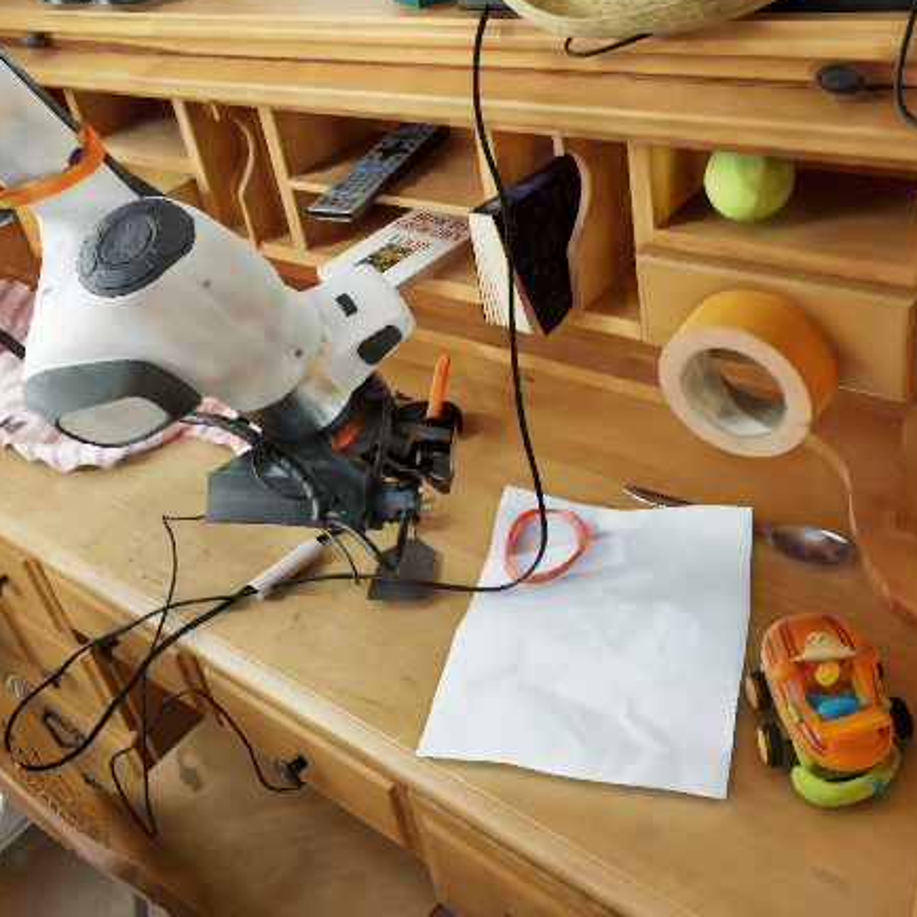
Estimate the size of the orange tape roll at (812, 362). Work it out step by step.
Real size: about 12.6 cm
Edges: (698, 435), (802, 310)
Apparent size = sqrt((802 - 698)^2 + (435 - 310)^2) = 163 px
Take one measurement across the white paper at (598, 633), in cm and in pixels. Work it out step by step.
Real size: about 21.6 cm
Edges: (465, 615), (743, 654)
Apparent size = sqrt((743 - 465)^2 + (654 - 615)^2) = 281 px
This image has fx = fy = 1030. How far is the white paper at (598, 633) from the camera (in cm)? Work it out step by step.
Depth = focal length * real size / apparent size = 1030 * 21.6 / 281 = 79.2 cm
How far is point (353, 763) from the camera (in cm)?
79.5
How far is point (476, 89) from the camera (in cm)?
71.9
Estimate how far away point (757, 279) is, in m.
0.741
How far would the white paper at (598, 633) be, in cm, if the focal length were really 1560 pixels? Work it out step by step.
Depth = focal length * real size / apparent size = 1560 * 21.6 / 281 = 119.9 cm
